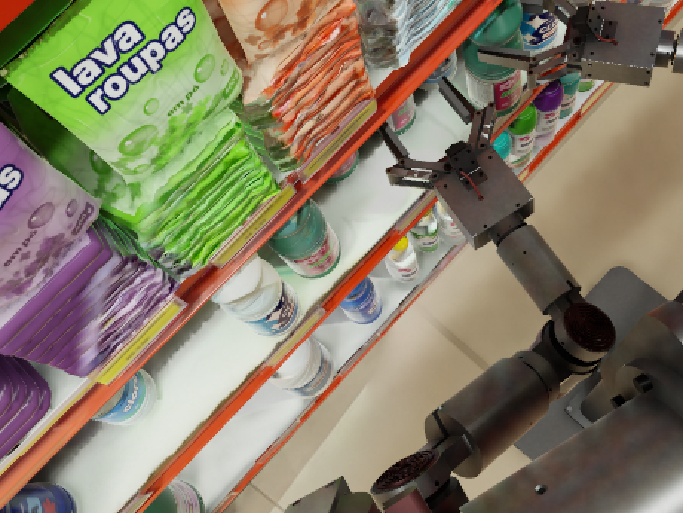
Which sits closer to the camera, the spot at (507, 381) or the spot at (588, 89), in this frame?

the spot at (507, 381)

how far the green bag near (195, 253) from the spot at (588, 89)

1019 millimeters

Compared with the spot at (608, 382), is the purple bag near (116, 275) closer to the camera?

no

